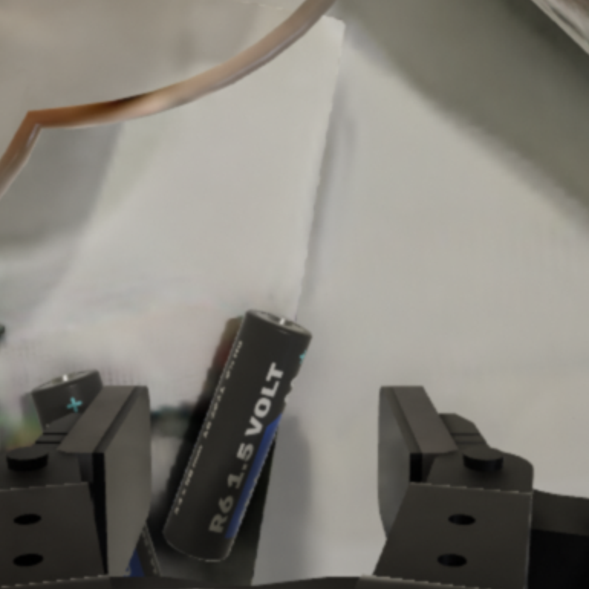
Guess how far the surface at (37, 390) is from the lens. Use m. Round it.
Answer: Depth: 0.19 m.
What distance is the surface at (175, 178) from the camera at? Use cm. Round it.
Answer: It's 20 cm away.
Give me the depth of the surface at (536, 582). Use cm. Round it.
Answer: Its depth is about 12 cm.
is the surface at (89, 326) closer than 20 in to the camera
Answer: yes
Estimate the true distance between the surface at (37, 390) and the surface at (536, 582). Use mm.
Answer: Somewhere around 111 mm.
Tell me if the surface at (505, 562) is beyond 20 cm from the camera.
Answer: no
